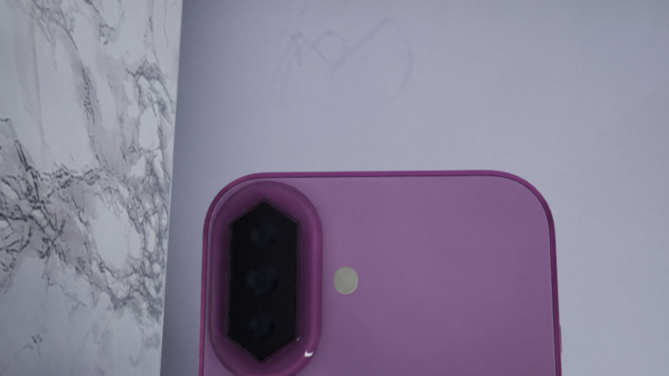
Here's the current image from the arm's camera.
For the spot at pixel (x=10, y=202) and the spot at pixel (x=234, y=342), whose distance to the camera is larger?

The spot at pixel (x=10, y=202)

For the spot at pixel (x=340, y=175) and the spot at pixel (x=34, y=125), whose distance to the camera is larger?

The spot at pixel (x=34, y=125)

Check: the spot at pixel (x=270, y=281) nearer than 0.094 m to camera? Reply YES or NO.

NO

Give the 3D distance separating the spot at pixel (x=10, y=202) and the spot at pixel (x=302, y=270). No need to be exact.

0.29 m

distance from camera to the spot at pixel (x=212, y=307)? No need to be exact.

0.14 m

How far away does the spot at pixel (x=302, y=270) sit from the point where this was shot? No need to be exact.

0.14 m

